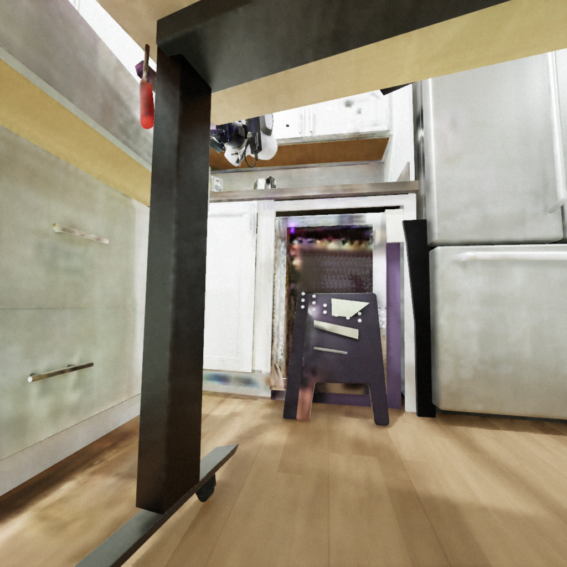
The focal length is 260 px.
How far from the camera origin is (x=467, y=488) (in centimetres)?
60.0

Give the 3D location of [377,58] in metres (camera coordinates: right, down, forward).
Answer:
(0.179, -0.427, 0.497)

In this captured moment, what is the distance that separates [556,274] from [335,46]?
1008 mm

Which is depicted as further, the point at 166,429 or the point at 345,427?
the point at 345,427

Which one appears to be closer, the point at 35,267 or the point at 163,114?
the point at 163,114

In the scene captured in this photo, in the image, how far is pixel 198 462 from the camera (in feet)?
1.520

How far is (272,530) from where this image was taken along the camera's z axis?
0.478 m

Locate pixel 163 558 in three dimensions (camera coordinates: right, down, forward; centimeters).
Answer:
(-19.4, 44.3, 42.2)

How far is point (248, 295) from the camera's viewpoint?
1127mm

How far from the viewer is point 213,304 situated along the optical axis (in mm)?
1158

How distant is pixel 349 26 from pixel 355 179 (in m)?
1.415

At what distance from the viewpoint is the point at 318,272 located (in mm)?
1110

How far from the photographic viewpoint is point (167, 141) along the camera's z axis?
1.446 feet

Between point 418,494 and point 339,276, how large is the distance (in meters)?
0.719

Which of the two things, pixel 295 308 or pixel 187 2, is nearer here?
pixel 187 2

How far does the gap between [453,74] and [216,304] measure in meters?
1.308

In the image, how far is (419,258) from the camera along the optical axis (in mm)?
1023

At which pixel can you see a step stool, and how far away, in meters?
[345,338], 0.995 meters
